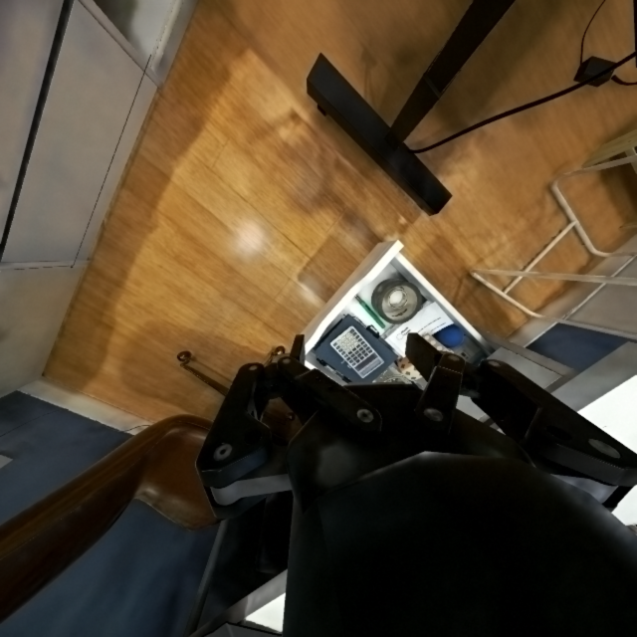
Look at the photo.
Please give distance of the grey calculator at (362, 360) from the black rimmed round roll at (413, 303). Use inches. That's roughly 7.1 inches.
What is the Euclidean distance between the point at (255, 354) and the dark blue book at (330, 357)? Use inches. Somewhere around 28.1 inches.
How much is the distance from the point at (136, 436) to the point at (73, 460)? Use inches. Looks like 32.0 inches.
